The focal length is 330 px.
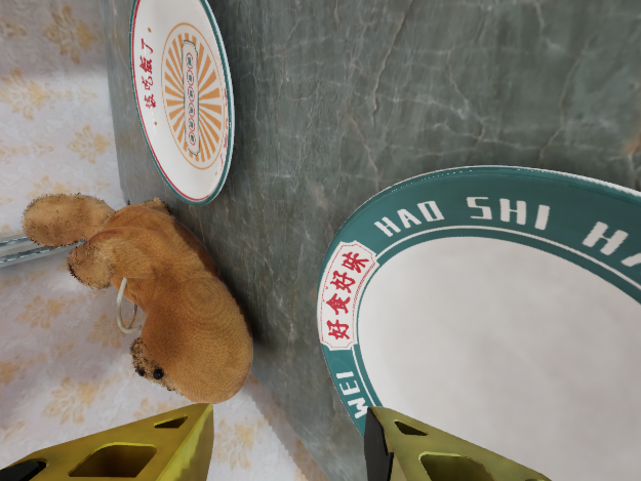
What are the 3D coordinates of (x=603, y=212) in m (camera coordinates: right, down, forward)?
(0.077, -0.008, 0.098)

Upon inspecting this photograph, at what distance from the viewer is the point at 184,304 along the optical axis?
284 mm

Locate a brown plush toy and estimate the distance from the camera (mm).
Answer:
[164, 253], 298 mm

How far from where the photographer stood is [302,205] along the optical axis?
0.741 feet

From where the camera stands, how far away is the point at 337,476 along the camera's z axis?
0.294 metres

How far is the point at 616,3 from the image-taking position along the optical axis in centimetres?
10.4

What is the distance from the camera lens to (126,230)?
281mm

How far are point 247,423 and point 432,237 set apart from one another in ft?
1.189

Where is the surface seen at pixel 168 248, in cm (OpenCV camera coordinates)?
(-14.3, 0.8, 30.5)

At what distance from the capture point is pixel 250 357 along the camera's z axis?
11.77 inches

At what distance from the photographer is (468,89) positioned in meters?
0.137

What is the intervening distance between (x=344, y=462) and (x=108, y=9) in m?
0.526

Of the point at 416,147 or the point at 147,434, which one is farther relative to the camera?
the point at 416,147

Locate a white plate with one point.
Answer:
[176, 91]

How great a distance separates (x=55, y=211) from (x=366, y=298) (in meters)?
0.359

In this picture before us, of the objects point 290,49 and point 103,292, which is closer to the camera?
point 290,49

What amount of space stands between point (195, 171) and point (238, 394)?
0.939 feet

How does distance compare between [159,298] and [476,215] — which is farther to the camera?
[159,298]

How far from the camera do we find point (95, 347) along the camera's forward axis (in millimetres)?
411
